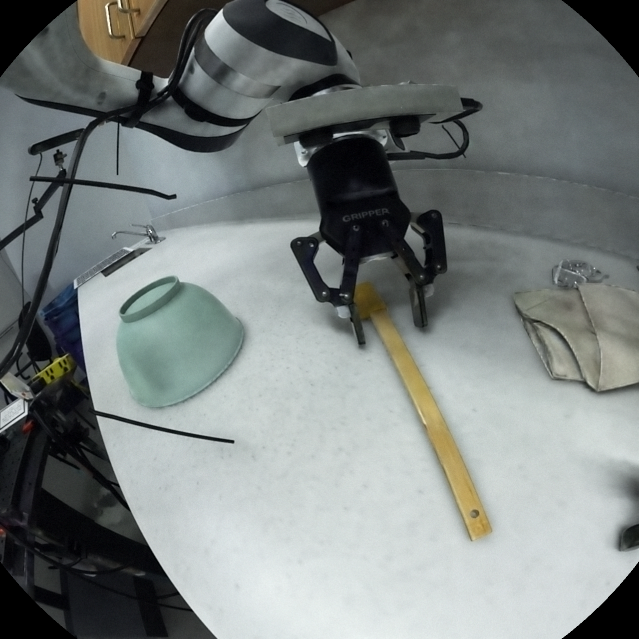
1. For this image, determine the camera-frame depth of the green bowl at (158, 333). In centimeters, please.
22.7 cm.
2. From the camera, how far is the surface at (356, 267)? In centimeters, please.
22.0 cm.
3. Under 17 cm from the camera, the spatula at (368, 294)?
No.
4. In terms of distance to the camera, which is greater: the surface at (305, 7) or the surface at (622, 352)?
The surface at (305, 7).
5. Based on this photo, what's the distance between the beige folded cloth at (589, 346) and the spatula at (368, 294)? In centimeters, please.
23.2 cm.
